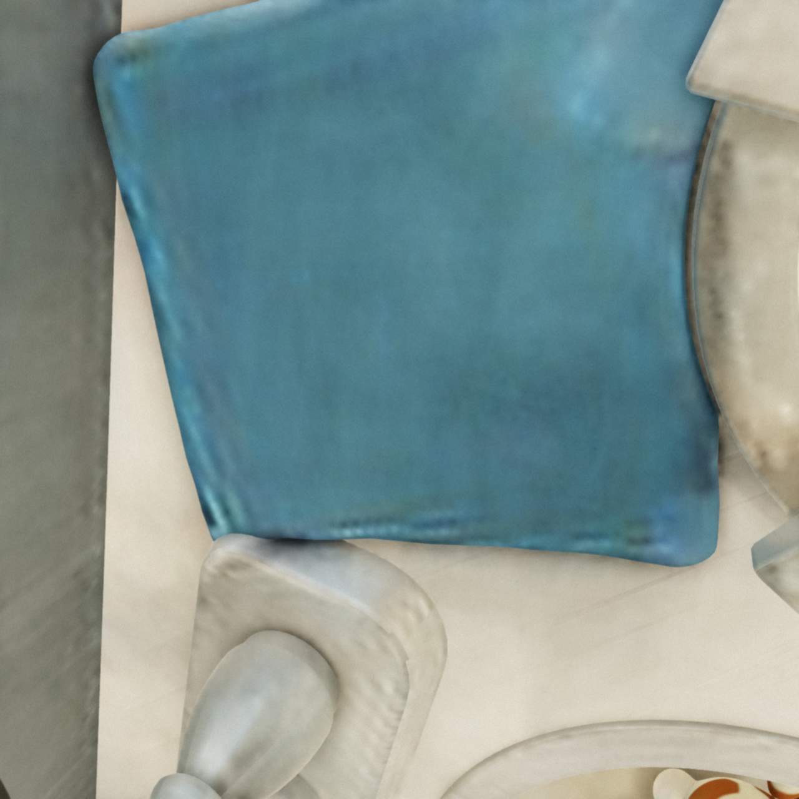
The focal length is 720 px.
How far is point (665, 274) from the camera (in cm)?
11.0
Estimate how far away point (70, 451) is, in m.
0.172
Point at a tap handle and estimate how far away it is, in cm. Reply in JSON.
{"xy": [248, 748], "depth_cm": 13.7}
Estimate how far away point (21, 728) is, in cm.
19.4
